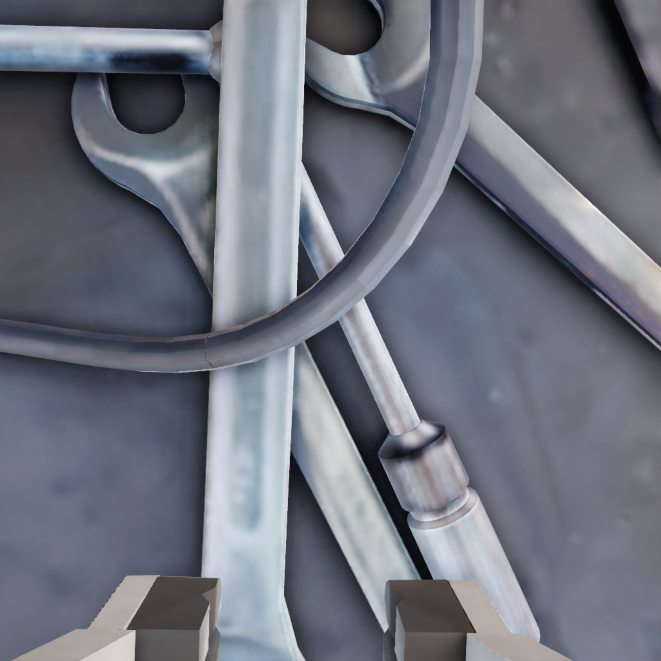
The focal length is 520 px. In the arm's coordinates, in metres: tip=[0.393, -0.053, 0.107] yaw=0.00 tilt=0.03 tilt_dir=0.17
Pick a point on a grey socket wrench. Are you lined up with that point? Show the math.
Grey socket wrench: at (417, 465)
Spot straight below the gripper: (301, 539)
Gap right in the image ≈ 0.022 m
Gap up in the image ≈ 0.022 m
Image right, in the arm's axes = (cos(yaw), sin(yaw)) = (cos(0.00), sin(0.00)) = (1.000, 0.000)
Image up, in the arm's axes = (-sin(yaw), cos(yaw)) = (0.000, 1.000)
Move = gap right × image right + gap up × image up = 0.022 × (1.000, 0.000) + 0.022 × (0.000, 1.000) = (0.022, 0.022) m
Goal = tip + move = (0.393, -0.053) + (0.022, 0.022) = (0.415, -0.031) m
Distance to move = √(0.022² + 0.022²) = 0.031 m
Lined up (within 0.02 m)? 0.031 ≥ 0.02, so no
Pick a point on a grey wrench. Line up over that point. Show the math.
Grey wrench: at (524, 181)
Spot straight below the gripper: (301, 539)
Gap right in the image ≈ 0.046 m
Gap up in the image ≈ 0.082 m
Image right, in the arm's axes = (cos(yaw), sin(yaw)) = (cos(0.00), sin(0.00)) = (1.000, 0.000)
Image up, in the arm's axes = (-sin(yaw), cos(yaw)) = (0.000, 1.000)
Move = gap right × image right + gap up × image up = 0.046 × (1.000, 0.000) + 0.082 × (0.000, 1.000) = (0.046, 0.082) m
Goal = tip + move = (0.393, -0.053) + (0.046, 0.082) = (0.439, 0.029) m
Distance to move = √(0.046² + 0.082²) = 0.094 m
Already lined up (within 0.02 m)? 0.094 ≥ 0.02, so no
